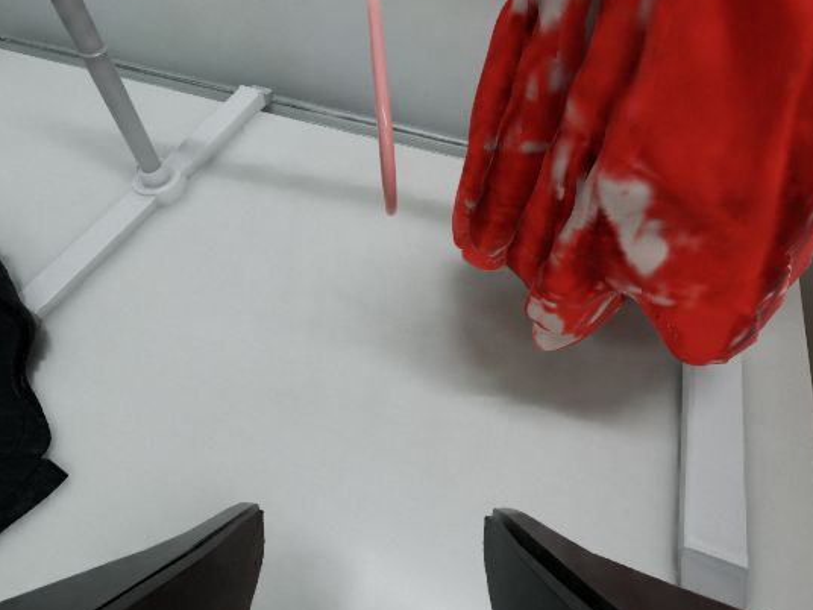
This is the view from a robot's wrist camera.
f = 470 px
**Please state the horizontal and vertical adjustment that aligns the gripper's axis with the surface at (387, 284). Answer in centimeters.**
0.3 centimeters to the right and 10.6 centimeters down

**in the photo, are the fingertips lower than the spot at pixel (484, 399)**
yes

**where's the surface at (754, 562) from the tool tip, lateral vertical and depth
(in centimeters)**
21.5 centimeters to the right, 18.8 centimeters down and 10.9 centimeters forward

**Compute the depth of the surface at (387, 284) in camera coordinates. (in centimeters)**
41.0 centimeters

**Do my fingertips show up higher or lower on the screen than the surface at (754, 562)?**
higher

